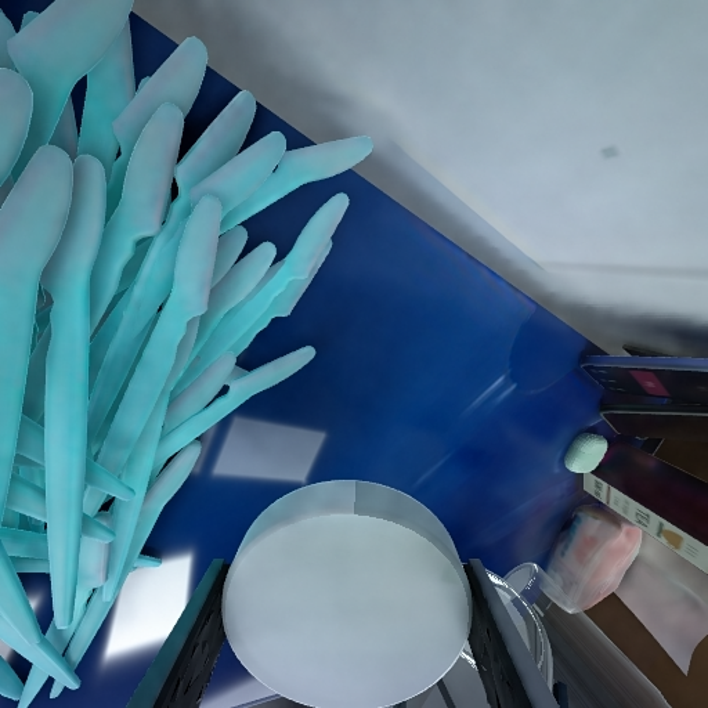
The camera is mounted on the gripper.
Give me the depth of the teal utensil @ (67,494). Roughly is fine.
about 9 cm

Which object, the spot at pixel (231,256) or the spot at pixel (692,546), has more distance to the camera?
the spot at pixel (692,546)

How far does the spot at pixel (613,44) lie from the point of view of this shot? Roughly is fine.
about 7 cm

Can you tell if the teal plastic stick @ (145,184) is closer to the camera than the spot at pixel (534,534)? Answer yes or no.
yes

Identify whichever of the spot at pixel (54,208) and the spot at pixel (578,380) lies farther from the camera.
the spot at pixel (578,380)

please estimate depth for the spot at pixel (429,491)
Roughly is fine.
about 23 cm

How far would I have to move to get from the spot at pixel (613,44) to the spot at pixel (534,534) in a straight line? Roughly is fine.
about 42 cm

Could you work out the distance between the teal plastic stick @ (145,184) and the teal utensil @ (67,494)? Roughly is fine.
about 10 cm

